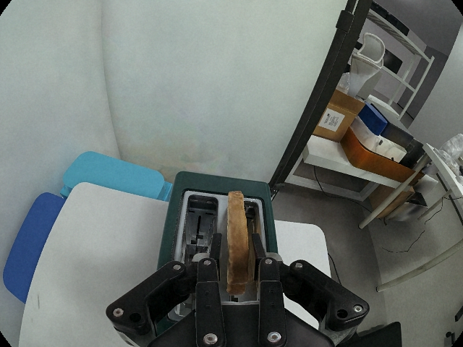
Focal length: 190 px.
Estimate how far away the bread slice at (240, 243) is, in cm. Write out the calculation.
Physical size: about 1.5 cm
Edges: (228, 243), (248, 243)
Size in the image = 248 - 228 = 20 px
Depth = focal length * physical size / size in the image = 190 * 1.5 / 20 = 14.2 cm
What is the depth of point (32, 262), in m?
0.220
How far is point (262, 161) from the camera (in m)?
0.817
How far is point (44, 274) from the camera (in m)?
0.206
